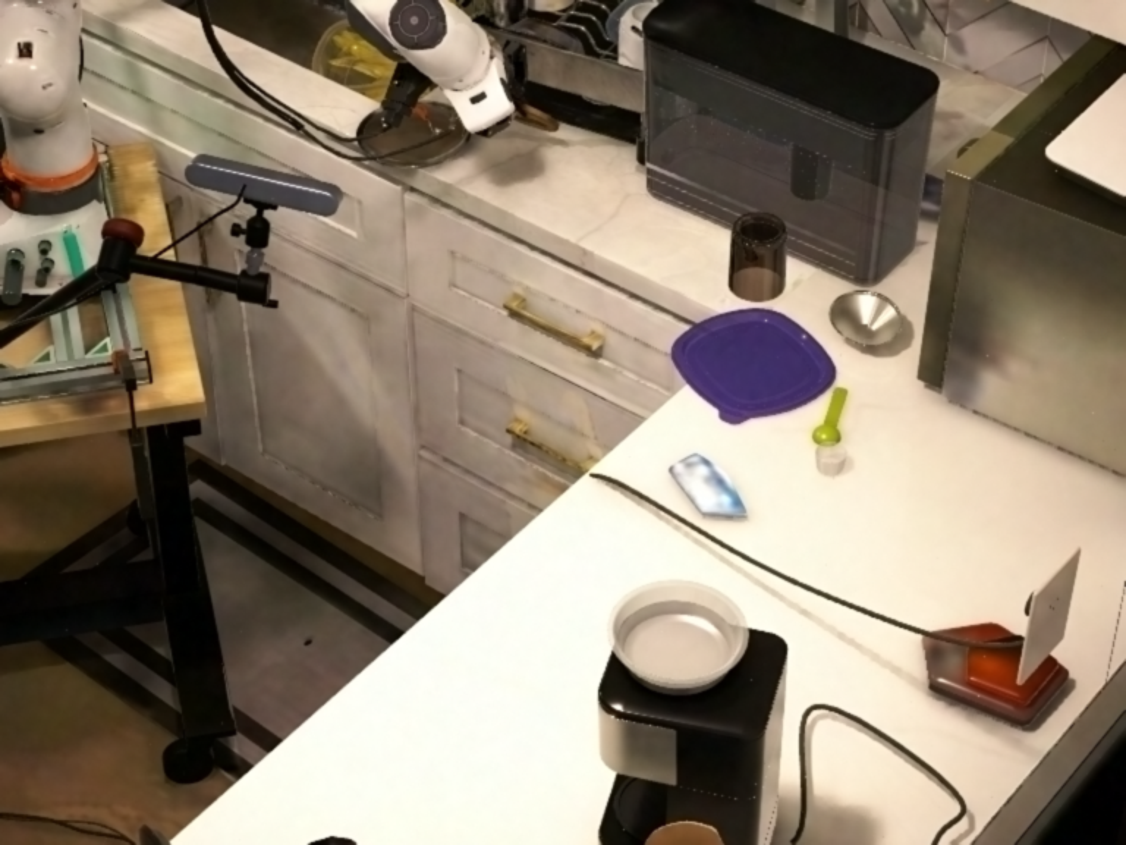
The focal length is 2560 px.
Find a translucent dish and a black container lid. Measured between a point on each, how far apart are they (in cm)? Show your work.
Translucent dish: pixel (705, 644), depth ≈ 239.3 cm
Black container lid: pixel (730, 34), depth ≈ 315.7 cm
Difference across the image ≈ 69.0 cm
Depth difference = 315.7 − 239.3 = 76.4 cm
Straight-line distance = √(difference across the image² + depth difference²) = √(69.0² + 76.4²) = 102.9 cm
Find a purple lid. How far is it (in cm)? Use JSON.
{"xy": [716, 360], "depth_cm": 308.8}
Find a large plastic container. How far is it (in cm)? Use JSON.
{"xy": [689, 131], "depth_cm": 321.5}
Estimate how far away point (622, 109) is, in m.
3.48
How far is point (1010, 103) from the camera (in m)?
3.49
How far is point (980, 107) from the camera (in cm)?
348.2
